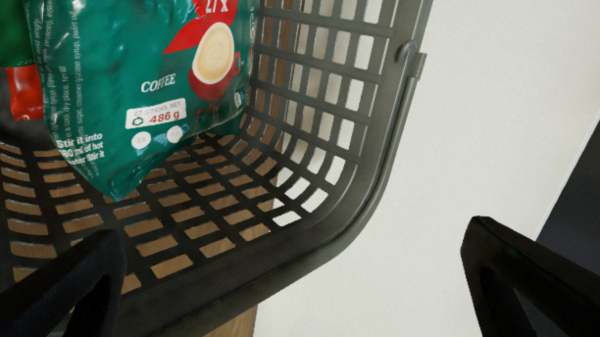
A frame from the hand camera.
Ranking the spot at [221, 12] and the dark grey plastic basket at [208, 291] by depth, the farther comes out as the spot at [221, 12].
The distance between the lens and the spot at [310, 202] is 0.59 m.
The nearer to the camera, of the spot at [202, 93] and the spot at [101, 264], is the spot at [101, 264].
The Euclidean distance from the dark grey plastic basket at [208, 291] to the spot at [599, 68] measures 0.37 m.
